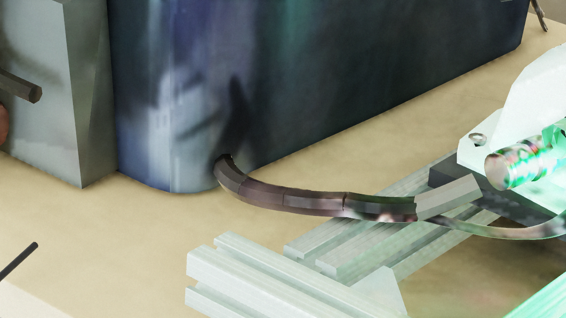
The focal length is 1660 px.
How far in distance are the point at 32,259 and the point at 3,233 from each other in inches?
1.38

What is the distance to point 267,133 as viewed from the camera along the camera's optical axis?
3.604 ft

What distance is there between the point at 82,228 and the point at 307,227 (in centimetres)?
14.1

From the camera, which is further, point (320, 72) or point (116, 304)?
point (320, 72)

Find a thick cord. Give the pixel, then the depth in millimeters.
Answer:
(356,202), 968 millimeters

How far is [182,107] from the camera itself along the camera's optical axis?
1.033 meters

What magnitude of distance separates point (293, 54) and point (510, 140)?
16.0 centimetres

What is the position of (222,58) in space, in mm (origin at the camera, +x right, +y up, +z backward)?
(-37, 63, -1028)

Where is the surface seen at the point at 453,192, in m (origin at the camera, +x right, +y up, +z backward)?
(0.099, -0.020, -0.963)

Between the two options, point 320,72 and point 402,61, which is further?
point 402,61

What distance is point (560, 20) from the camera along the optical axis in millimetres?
2916

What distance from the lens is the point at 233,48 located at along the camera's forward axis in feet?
3.390

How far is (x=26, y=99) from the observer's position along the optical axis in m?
1.006

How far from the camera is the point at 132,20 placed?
1015 millimetres

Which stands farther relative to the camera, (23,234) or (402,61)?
(402,61)

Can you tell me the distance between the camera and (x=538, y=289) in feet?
3.265

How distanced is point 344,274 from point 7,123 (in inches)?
10.86

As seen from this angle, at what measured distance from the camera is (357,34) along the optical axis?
1.133 m
